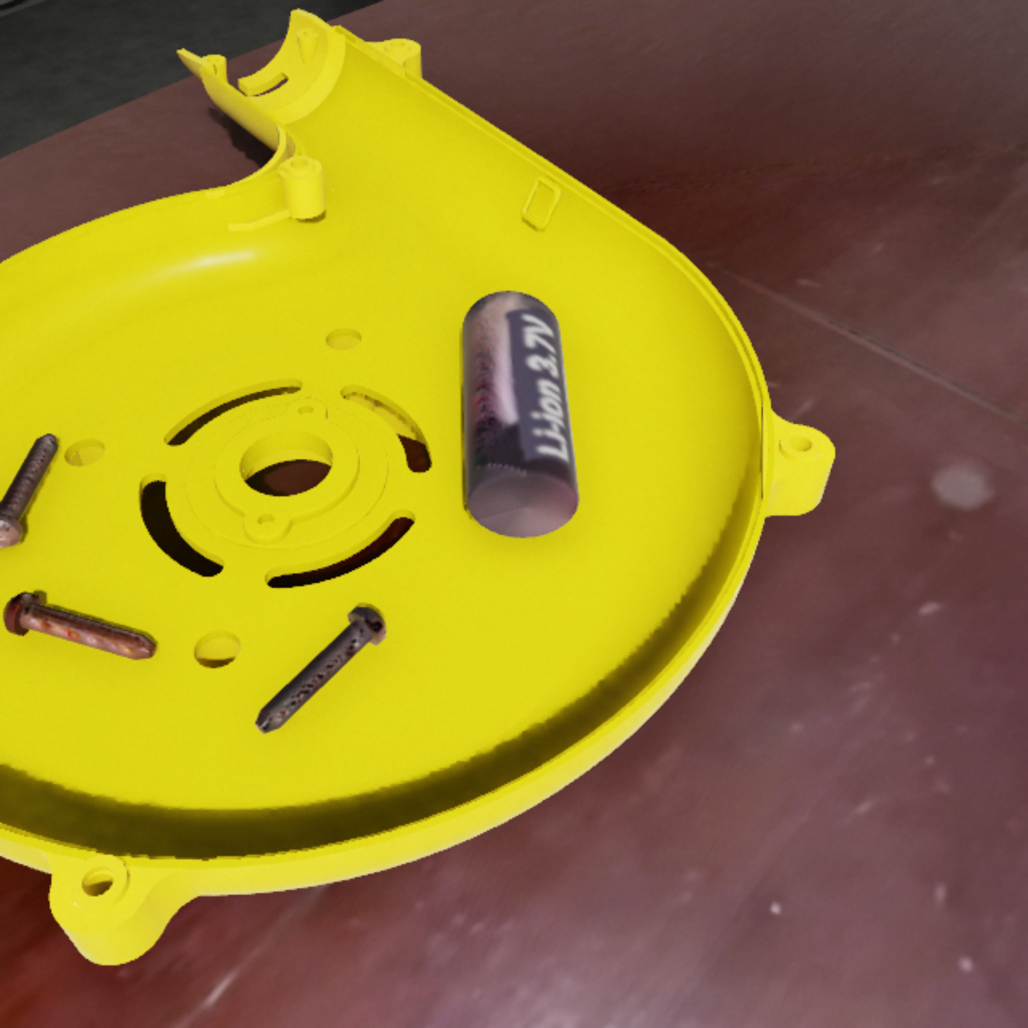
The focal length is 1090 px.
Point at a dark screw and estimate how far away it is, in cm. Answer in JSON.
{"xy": [305, 681], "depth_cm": 16.0}
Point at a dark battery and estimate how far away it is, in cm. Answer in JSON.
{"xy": [534, 429], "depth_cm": 17.8}
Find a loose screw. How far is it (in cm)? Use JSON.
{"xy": [16, 615], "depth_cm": 16.7}
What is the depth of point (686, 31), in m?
0.373
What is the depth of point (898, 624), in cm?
20.3
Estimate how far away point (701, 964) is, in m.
0.161
